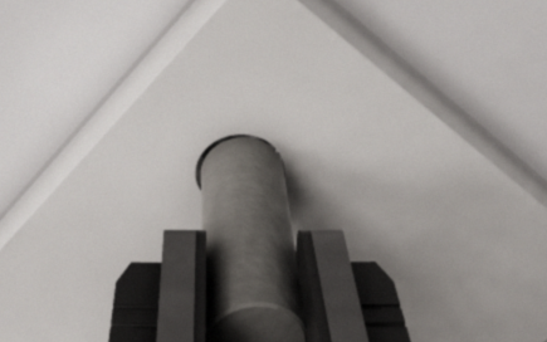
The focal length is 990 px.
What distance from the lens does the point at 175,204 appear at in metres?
0.192

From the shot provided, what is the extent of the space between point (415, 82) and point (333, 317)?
68 millimetres

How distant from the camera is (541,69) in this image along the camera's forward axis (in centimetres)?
19.7

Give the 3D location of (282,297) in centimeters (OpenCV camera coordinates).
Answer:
(0.1, 1.9, 14.6)

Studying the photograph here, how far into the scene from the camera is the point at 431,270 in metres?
0.205

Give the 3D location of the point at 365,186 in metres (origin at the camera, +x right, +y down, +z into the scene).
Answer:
(0.017, 0.003, 0.193)

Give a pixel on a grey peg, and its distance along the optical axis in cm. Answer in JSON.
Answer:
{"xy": [248, 319], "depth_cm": 14.4}

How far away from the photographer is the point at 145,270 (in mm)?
151

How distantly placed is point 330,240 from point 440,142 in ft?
0.148

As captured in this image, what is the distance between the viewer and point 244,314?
0.143 meters

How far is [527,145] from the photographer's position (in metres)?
0.207

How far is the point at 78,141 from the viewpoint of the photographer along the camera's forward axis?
19.3 cm

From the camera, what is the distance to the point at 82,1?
18.3 cm
